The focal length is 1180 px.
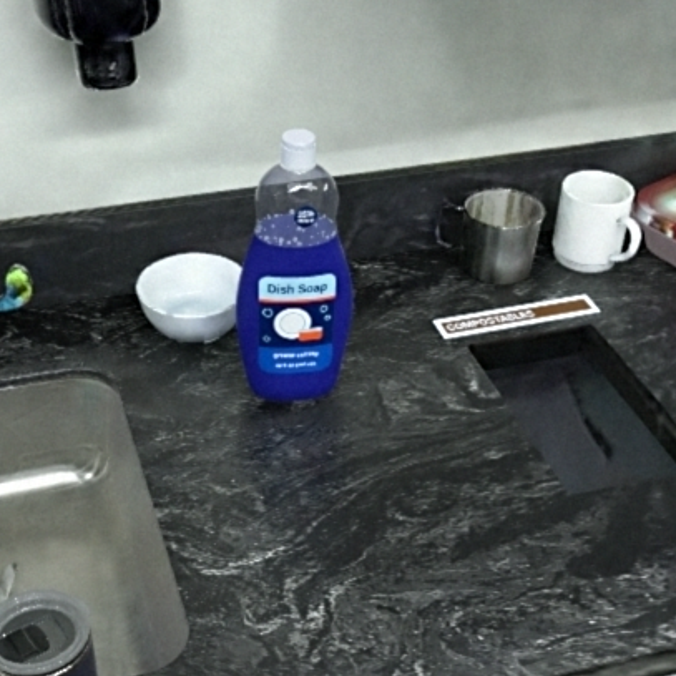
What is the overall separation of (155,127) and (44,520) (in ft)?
1.38

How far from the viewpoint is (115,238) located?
1.25 m

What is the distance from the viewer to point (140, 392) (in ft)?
3.80

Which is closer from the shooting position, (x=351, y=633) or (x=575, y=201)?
(x=351, y=633)

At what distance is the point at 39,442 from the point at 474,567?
0.50m

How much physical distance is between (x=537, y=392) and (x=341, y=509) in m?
0.53

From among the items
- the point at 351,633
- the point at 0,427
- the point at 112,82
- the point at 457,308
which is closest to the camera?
the point at 351,633

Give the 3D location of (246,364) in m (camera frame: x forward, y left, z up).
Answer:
(1.139, 0.088, -0.026)

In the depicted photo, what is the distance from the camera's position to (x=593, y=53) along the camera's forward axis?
1338 millimetres

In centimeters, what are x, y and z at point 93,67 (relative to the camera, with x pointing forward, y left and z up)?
(105.8, 21.7, 24.0)

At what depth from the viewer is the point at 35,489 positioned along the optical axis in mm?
1238

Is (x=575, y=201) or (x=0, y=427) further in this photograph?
(x=575, y=201)

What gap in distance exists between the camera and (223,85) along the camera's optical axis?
3.980 ft

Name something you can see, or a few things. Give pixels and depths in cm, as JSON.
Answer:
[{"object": "clear lid", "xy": [17, 625], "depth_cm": 96.8}, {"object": "faucet handle", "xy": [24, 284], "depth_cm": 114.2}, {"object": "blue dish soap bottle", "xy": [301, 235], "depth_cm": 104.2}, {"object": "red container lid", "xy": [650, 205], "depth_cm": 139.8}]

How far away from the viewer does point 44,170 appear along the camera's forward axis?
1200 millimetres

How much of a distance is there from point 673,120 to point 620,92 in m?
0.09

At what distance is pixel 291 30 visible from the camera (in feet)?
3.95

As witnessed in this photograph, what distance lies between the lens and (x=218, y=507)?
103.4 centimetres
